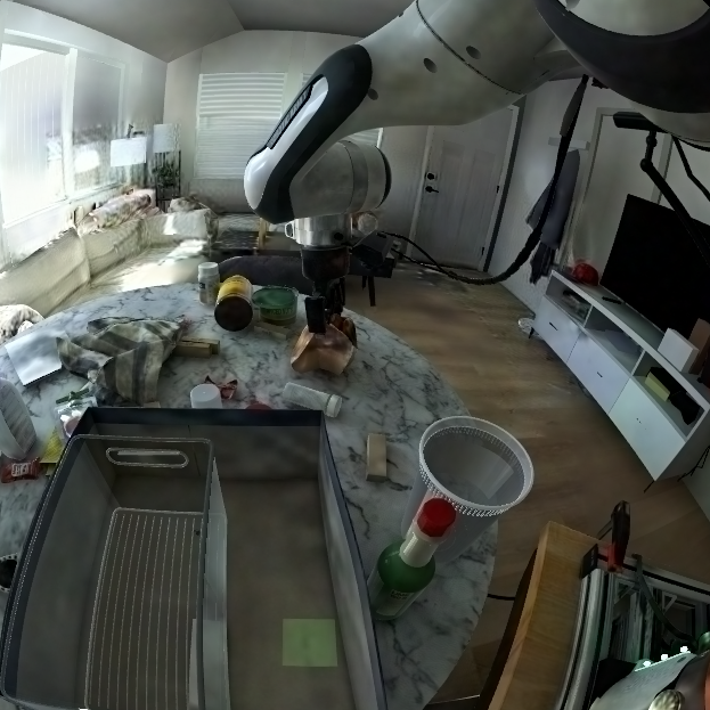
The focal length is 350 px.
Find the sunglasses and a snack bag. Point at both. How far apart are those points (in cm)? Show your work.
Sunglasses: pixel (1, 572), depth ≈ 20.8 cm
Snack bag: pixel (341, 351), depth ≈ 55.9 cm
Difference in the image plane ≈ 44.7 cm
Depth difference = 55.9 − 20.8 = 35.1 cm
Distance = √(difference in the image plane² + depth difference²) = √(44.7² + 35.1²) = 56.8 cm
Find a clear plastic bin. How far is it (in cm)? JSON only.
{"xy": [91, 555], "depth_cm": 26.0}
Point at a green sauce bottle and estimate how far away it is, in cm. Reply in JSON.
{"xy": [392, 589], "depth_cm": 23.9}
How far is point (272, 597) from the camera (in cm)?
29.4
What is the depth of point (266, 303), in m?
0.671
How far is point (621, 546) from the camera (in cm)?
32.1
